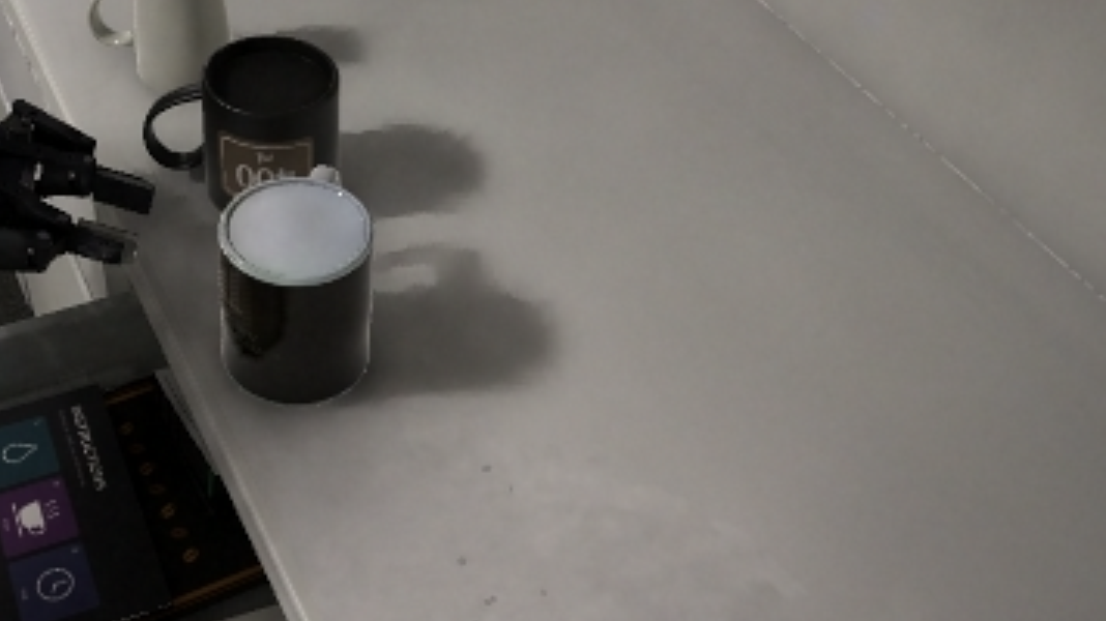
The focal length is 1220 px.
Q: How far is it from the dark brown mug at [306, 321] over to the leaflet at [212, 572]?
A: roughly 27.1 centimetres
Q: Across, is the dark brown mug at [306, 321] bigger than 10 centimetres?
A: no
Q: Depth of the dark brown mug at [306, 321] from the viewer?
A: roughly 65.4 centimetres
